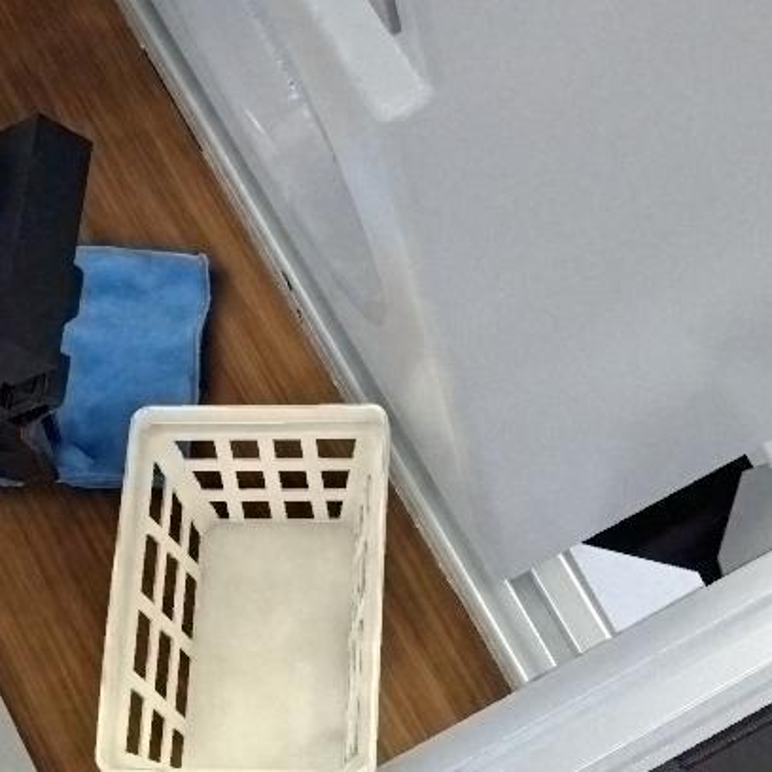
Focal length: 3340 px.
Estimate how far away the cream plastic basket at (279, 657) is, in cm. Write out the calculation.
Physical size ≈ 10.1 cm
Edge pixels: (112, 582), (381, 594)
Apparent size = √((381 − 112)² + (594 − 582)²) = 269 px
Distance = focal length × physical size / apparent size = 3340 × 10.1 / 269 = 125.4 cm
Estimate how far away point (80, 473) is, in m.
1.306
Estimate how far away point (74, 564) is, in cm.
130.8
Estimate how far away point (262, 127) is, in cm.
130.1
